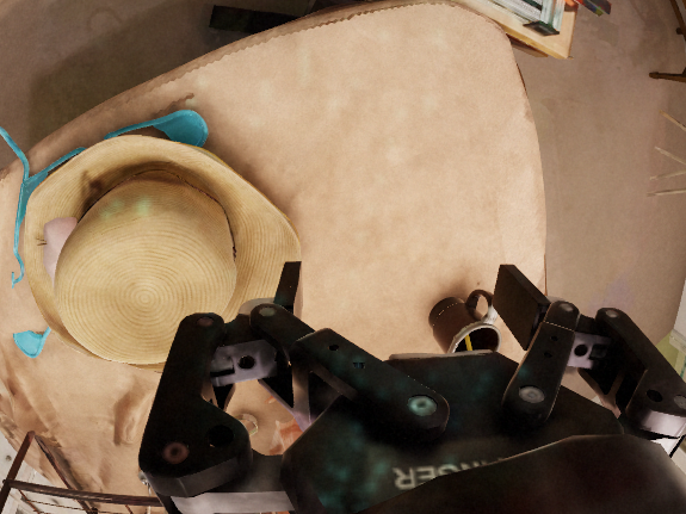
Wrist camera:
The distance from the camera to the straw hat at <180, 215> is eleven inches.
The shoe rack at <113, 497> is at a depth of fourteen inches.
Pixel <69, 369> sits deeper in the scene than pixel <137, 138>, by six inches.
In the real scene, pixel <264, 111> and the blue hanger at <38, 177> are separated by eleven inches, point to point.
The nearer to the camera, of pixel <152, 289> and pixel <264, 111>, is pixel <152, 289>.
